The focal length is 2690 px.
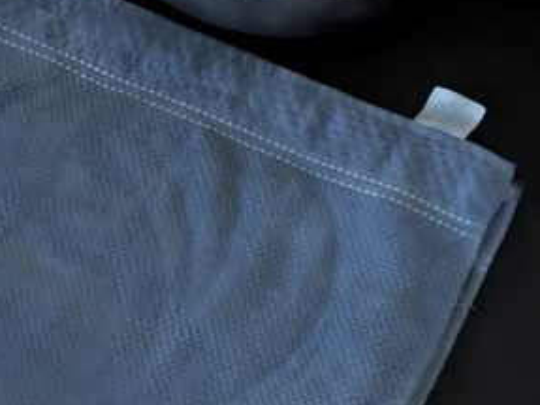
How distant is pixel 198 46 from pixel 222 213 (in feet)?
0.432

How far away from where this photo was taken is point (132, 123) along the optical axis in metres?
1.714

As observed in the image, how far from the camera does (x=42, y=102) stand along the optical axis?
5.623ft

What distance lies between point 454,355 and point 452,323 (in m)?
0.022

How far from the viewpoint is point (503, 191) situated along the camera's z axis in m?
1.700

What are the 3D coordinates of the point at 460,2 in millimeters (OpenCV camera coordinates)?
(127, -133, 1797)

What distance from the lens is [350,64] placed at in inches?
69.34

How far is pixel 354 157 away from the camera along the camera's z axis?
67.25 inches

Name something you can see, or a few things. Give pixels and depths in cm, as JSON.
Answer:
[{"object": "blue towel", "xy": [192, 196], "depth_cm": 168.3}]

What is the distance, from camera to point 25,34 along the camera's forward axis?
1.745 metres

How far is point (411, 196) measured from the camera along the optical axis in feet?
5.557

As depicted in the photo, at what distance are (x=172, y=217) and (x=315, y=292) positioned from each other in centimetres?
10.3

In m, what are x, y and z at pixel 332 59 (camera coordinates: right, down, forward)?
(0.041, -0.094, 1.763)

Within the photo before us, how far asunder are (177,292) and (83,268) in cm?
6.0

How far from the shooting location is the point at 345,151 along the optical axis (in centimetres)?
171.1
